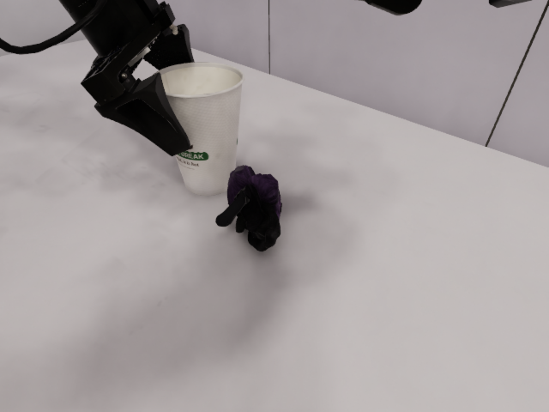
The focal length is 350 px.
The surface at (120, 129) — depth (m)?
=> The surface at (120, 129) lies at roughly 0.487 meters from the camera.
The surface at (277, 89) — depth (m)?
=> The surface at (277, 89) lies at roughly 0.609 meters from the camera.
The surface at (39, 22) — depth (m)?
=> The surface at (39, 22) lies at roughly 0.741 meters from the camera.
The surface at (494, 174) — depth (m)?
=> The surface at (494, 174) lies at roughly 0.418 meters from the camera.
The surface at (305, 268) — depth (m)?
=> The surface at (305, 268) lies at roughly 0.302 meters from the camera.
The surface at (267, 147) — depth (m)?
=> The surface at (267, 147) lies at roughly 0.457 meters from the camera.
